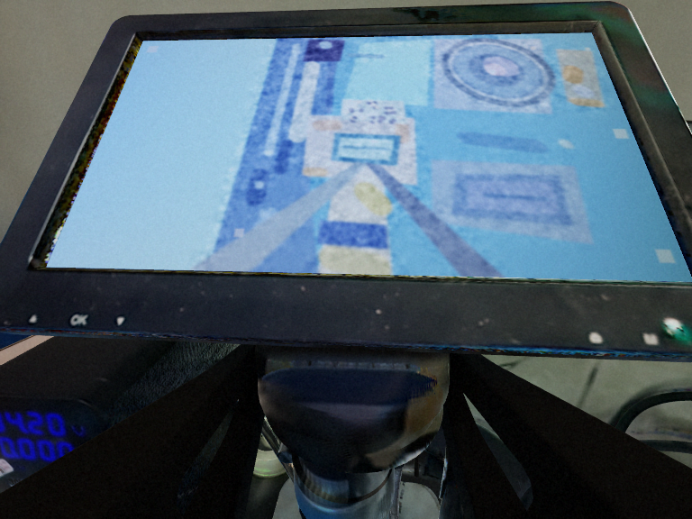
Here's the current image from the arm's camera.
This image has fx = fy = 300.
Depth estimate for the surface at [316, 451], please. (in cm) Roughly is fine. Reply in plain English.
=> The surface at [316, 451] appears at a camera distance of 7 cm.
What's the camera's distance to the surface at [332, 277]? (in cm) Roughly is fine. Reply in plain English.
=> The estimated depth of the surface at [332, 277] from the camera is 7 cm.
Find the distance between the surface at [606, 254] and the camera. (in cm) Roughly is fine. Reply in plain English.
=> The surface at [606, 254] sits 7 cm from the camera.
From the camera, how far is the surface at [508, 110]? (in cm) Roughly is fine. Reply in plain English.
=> From where the picture was taken, the surface at [508, 110] is about 9 cm away.
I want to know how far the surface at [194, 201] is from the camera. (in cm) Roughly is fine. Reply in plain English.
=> From the lens, the surface at [194, 201] is about 8 cm away.
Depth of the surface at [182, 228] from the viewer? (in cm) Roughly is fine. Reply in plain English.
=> The distance from the camera to the surface at [182, 228] comes out to 8 cm.
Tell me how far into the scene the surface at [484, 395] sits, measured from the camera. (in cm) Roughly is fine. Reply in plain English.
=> The range from the camera to the surface at [484, 395] is 7 cm.
